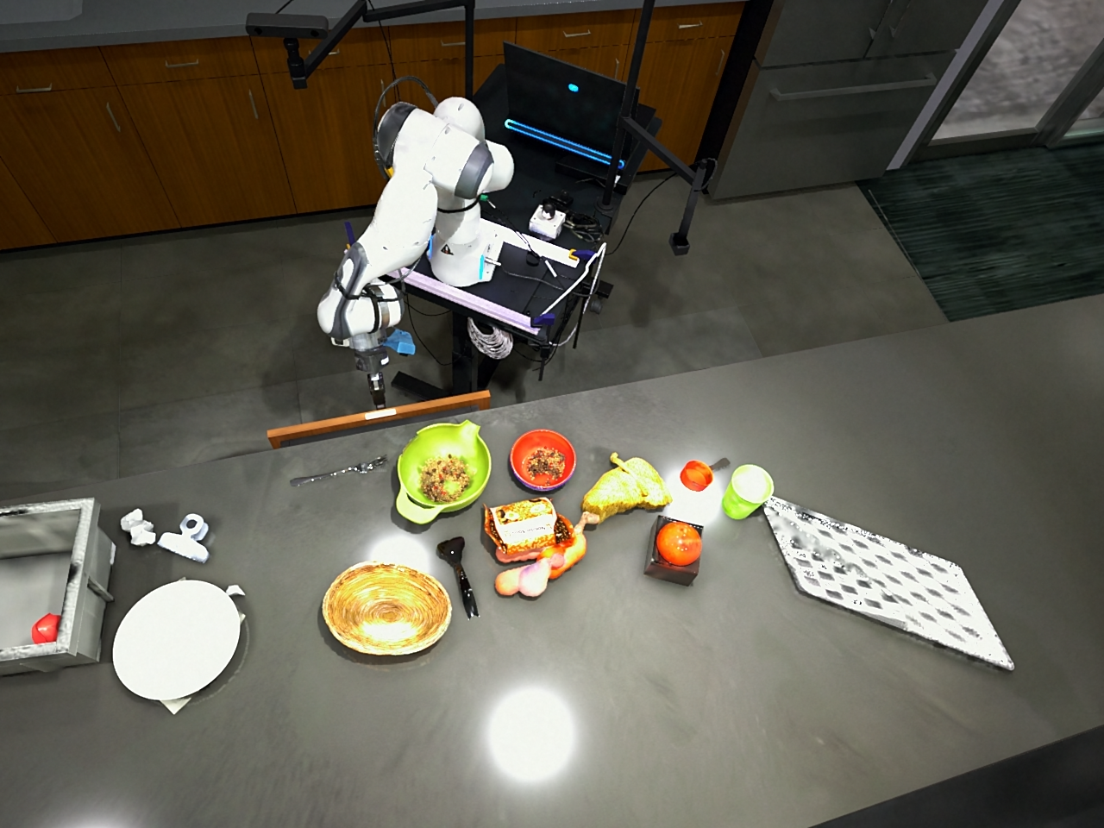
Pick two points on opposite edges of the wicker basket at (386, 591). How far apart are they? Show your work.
Real span ≈ 23.1 cm
Edges: (324, 607), (451, 607)
Apparent span = 451 − 324 = 127 px
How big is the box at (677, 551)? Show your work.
Real span ≈ 10.9 cm
Edges: (648, 544), (700, 557)
Apparent span = √((700 − 648)² + (557 − 544)²) = 54 px
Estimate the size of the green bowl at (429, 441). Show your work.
Real span ≈ 19.0 cm
Edges: (401, 483), (488, 453)
Apparent span = √((488 − 401)² + (483 − 453)²) = 92 px
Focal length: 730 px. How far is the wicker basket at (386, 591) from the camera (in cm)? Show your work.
Depth = focal length × real span ÷ apparent span = 730 × 23.1 ÷ 127 = 132.8 cm
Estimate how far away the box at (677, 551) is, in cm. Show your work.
Depth = focal length × real span ÷ apparent span = 730 × 10.9 ÷ 54 = 147.4 cm
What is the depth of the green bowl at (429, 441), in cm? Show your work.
Depth = focal length × real span ÷ apparent span = 730 × 19.0 ÷ 92 = 150.8 cm
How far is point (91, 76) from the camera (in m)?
2.35
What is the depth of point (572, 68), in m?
1.95
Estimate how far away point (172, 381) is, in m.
2.67
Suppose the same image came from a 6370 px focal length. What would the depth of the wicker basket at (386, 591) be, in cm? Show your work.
Depth = focal length × real span ÷ apparent span = 6370 × 23.1 ÷ 127 = 1158.6 cm
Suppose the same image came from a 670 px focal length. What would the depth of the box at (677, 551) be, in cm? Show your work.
Depth = focal length × real span ÷ apparent span = 670 × 10.9 ÷ 54 = 135.2 cm
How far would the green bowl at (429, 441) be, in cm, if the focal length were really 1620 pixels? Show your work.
Depth = focal length × real span ÷ apparent span = 1620 × 19.0 ÷ 92 = 334.6 cm
